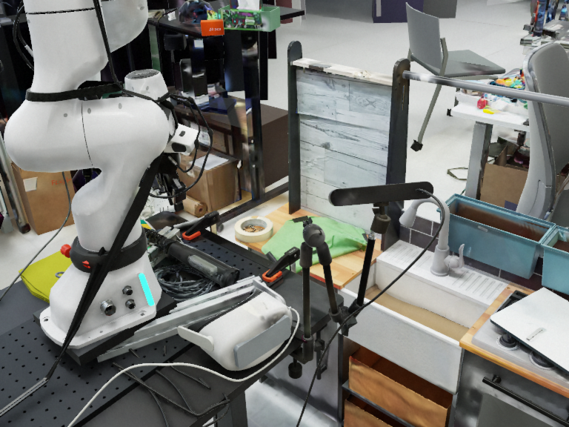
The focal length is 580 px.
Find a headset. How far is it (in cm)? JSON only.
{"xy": [238, 342], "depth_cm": 98.3}
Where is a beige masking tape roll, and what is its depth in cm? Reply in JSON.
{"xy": [261, 221], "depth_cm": 174.3}
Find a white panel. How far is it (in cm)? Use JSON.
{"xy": [539, 333], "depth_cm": 124.6}
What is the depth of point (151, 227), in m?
1.36
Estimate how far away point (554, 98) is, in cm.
119.2
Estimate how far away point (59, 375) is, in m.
1.02
